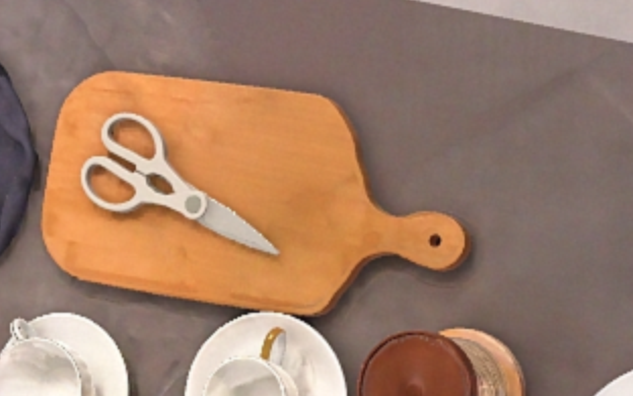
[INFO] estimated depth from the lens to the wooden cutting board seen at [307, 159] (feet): 5.2
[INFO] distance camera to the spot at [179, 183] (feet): 5.3
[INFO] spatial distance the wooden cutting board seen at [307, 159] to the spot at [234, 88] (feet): 0.3
